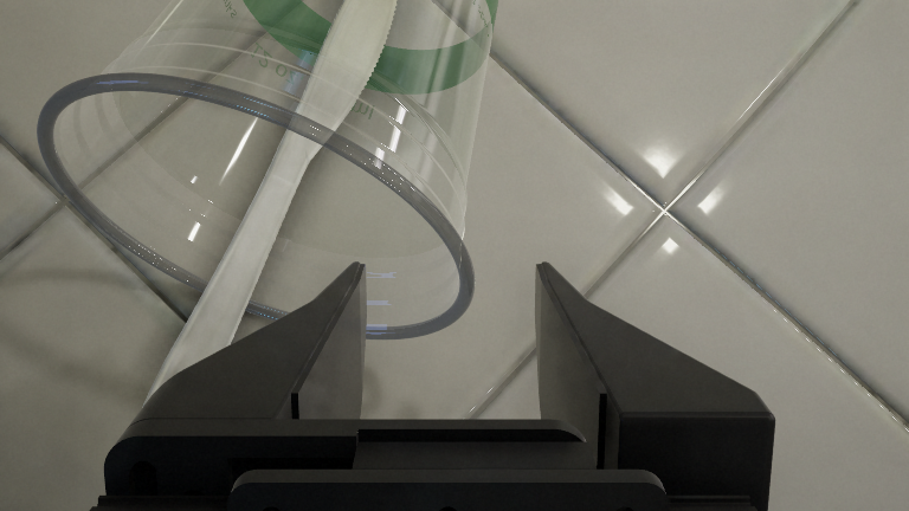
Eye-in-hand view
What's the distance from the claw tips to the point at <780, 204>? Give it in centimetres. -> Something like 11.8 cm.
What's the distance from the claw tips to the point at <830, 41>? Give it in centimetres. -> Something like 15.8 cm.
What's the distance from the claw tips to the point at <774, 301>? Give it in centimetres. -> Something like 11.0 cm.
